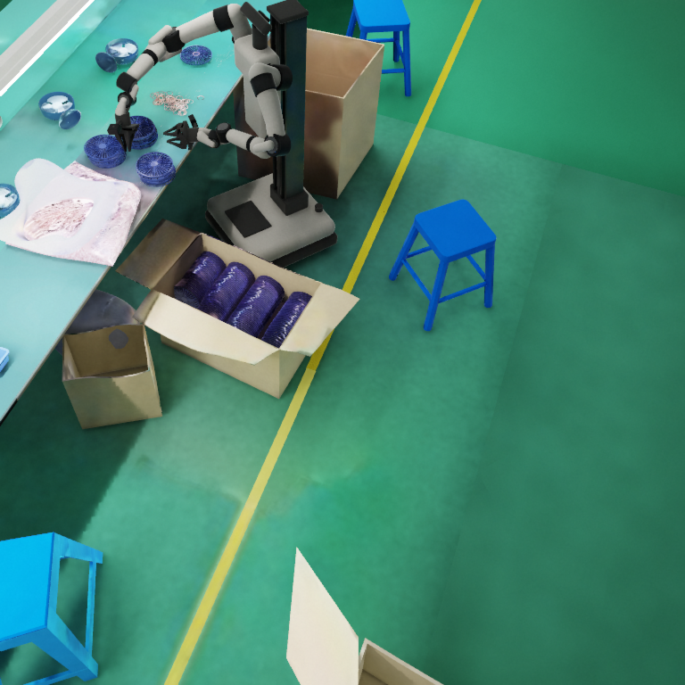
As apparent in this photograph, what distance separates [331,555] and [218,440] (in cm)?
67.8

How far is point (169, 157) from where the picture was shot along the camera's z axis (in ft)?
10.601

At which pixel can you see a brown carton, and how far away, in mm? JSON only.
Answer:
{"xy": [91, 387], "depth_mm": 3119}

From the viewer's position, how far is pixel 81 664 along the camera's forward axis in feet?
8.792

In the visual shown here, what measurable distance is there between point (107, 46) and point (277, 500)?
2164 millimetres

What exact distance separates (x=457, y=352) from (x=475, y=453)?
0.517m

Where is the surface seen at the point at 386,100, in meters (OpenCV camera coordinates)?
(0.259, -1.422, 4.715)

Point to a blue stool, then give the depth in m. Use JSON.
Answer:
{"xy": [39, 618], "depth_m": 2.451}

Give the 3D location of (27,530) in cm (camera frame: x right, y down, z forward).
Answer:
(-120.9, 72.0, 307.7)

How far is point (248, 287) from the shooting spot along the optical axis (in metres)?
3.554

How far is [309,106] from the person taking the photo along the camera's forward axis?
148.91 inches

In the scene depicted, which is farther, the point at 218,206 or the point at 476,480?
the point at 218,206

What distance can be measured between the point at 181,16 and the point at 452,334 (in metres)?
2.010

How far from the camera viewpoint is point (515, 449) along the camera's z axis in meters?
3.402

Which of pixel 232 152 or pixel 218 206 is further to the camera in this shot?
pixel 232 152

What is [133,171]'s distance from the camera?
127.44 inches

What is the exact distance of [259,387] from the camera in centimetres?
349.2

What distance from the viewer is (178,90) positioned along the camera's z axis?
11.649 feet

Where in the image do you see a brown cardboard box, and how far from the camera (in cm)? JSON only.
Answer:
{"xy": [178, 332], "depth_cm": 320.4}
